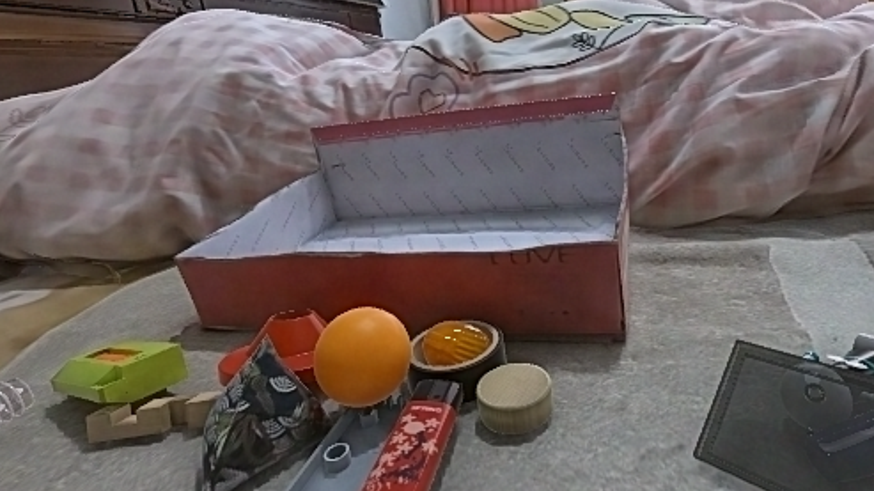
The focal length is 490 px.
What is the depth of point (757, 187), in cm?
37.4
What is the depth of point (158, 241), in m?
0.477
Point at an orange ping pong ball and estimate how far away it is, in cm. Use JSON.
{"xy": [357, 358], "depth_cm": 19.6}
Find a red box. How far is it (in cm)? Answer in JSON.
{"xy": [509, 257], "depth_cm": 25.0}
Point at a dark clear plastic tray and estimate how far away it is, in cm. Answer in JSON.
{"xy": [864, 479], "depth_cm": 14.6}
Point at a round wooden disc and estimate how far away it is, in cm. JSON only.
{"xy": [509, 394], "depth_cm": 20.1}
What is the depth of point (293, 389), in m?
0.201
